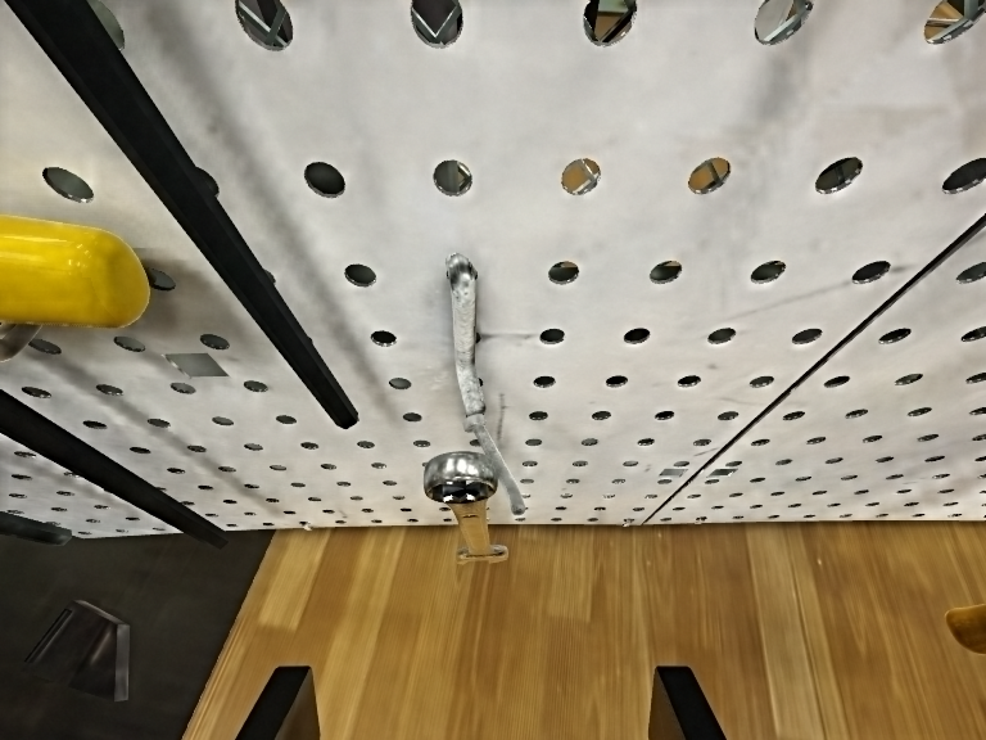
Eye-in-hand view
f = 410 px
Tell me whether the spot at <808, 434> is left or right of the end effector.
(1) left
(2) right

2

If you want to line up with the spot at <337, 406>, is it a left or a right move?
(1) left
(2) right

1

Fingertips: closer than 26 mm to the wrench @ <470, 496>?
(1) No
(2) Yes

1

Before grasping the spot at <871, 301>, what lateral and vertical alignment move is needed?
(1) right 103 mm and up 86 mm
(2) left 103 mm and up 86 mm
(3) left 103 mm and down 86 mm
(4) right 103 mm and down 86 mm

1

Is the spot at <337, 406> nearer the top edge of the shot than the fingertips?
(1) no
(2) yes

2

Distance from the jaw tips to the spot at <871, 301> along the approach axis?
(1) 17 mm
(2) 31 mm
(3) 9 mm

2

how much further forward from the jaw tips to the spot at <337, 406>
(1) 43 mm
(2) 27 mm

2

